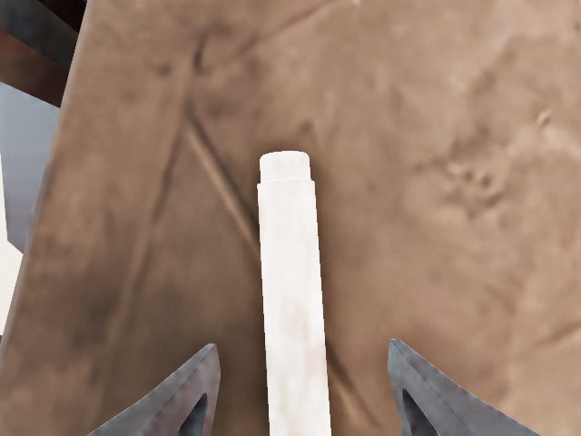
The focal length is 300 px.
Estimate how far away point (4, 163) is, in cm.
58.1
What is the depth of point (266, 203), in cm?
10.9
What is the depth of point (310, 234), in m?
0.110
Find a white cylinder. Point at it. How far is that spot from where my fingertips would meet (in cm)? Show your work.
Where the fingertips would meet: at (302, 355), depth ≈ 10.6 cm
White cylinder: at (280, 198), depth ≈ 10.7 cm
Ahead = object depth − fingertip depth = 10.7 − 10.6 = 0.1 cm
Right of the fingertips ≈ -0.8 cm
Down from the fingertips ≈ -5.5 cm
Distance = √(ahead² + right² + down²) = √(0.1² + (-0.8)² + (-5.5)²) = 5.6 cm
